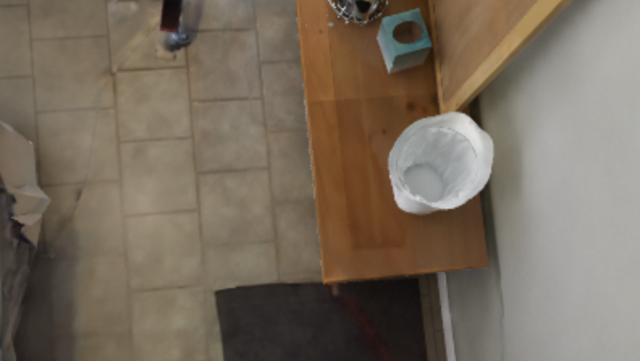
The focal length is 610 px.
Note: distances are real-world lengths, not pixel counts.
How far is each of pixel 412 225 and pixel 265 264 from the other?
0.999 m

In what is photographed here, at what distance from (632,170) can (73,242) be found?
2227mm

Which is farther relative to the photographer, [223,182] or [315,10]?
[223,182]

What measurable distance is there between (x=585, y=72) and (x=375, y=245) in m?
0.784

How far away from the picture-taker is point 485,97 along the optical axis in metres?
1.772

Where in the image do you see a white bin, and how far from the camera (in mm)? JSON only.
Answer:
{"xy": [464, 157], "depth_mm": 1566}

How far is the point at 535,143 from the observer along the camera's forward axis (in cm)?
140.8

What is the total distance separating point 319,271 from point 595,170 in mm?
1600

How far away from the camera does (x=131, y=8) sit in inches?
110.32

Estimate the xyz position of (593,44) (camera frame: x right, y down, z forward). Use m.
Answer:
(0.501, -0.247, 1.103)

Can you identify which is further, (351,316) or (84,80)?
(84,80)

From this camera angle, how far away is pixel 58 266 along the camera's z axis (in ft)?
8.444

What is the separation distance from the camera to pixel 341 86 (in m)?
1.823

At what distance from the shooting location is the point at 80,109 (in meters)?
2.709

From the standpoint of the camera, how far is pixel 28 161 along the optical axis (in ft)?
8.592

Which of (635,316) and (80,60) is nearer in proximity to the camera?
(635,316)

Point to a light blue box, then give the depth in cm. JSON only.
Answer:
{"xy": [406, 47], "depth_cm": 171.0}

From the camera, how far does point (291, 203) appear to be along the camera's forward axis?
263.5 centimetres

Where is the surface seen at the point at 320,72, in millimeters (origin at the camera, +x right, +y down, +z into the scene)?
(8, -310, 1831)
